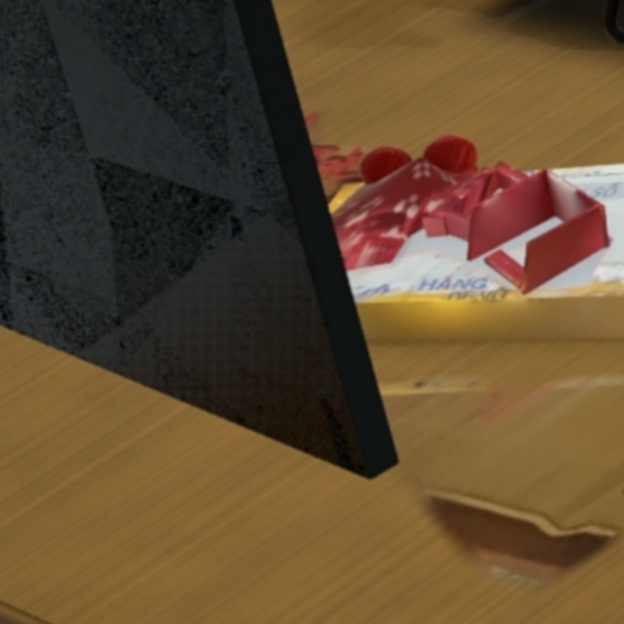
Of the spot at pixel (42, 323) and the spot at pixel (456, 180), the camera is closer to the spot at pixel (42, 323).
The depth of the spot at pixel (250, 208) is 1.69 m.
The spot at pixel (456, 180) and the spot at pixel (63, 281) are 1.38 m apart.
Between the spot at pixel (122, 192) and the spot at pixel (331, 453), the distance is 0.20 m.
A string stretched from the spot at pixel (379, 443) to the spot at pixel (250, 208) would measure 0.13 m.
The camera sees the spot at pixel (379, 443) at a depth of 1.68 m.
